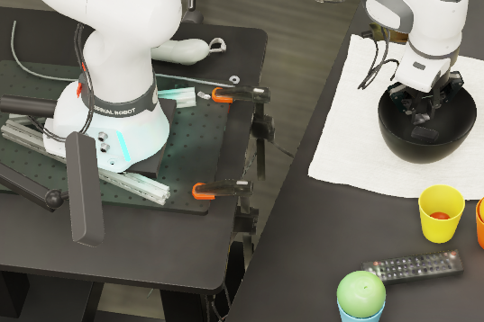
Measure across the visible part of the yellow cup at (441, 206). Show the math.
Physical size ≈ 10.2 cm
Endpoints: (441, 184), (441, 242)
Size in pixels = 242 - 184 = 58 px
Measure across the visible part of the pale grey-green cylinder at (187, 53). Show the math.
Physical size ≈ 4.7 cm
Endpoints: (187, 39), (188, 64)
Size in pixels = √((188 - 187)² + (64 - 39)²) = 25 px
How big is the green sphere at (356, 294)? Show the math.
Physical size ≈ 7.7 cm
Endpoints: (337, 294), (385, 294)
Size in pixels = 385 - 337 = 48 px
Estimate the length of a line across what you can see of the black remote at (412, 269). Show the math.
Physical size ≈ 4.6 cm
Endpoints: (410, 255), (414, 281)
Size in pixels = √((414 - 410)² + (281 - 255)²) = 26 px
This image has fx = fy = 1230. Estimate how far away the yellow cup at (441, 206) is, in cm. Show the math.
Distance from the camera = focal length · physical size / size in pixels = 1230 · 10.2 / 58 = 216.3 cm
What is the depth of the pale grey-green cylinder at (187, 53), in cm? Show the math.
Distance from the camera = focal length · physical size / size in pixels = 1230 · 4.7 / 25 = 231.2 cm
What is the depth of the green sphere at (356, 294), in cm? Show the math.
Distance from the camera = focal length · physical size / size in pixels = 1230 · 7.7 / 48 = 197.3 cm
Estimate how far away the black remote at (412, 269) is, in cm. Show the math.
Distance from the camera = focal length · physical size / size in pixels = 1230 · 4.6 / 26 = 217.6 cm
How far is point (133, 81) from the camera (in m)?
2.022
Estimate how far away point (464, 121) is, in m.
2.240
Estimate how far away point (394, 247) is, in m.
2.159
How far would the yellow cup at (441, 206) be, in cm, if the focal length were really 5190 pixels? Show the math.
Distance from the camera = focal length · physical size / size in pixels = 5190 · 10.2 / 58 = 912.7 cm
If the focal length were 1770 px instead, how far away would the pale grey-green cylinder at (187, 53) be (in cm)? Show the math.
Distance from the camera = focal length · physical size / size in pixels = 1770 · 4.7 / 25 = 332.8 cm
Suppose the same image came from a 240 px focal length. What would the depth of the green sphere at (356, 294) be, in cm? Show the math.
Distance from the camera = focal length · physical size / size in pixels = 240 · 7.7 / 48 = 38.5 cm
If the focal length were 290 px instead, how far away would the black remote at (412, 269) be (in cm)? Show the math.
Distance from the camera = focal length · physical size / size in pixels = 290 · 4.6 / 26 = 51.3 cm
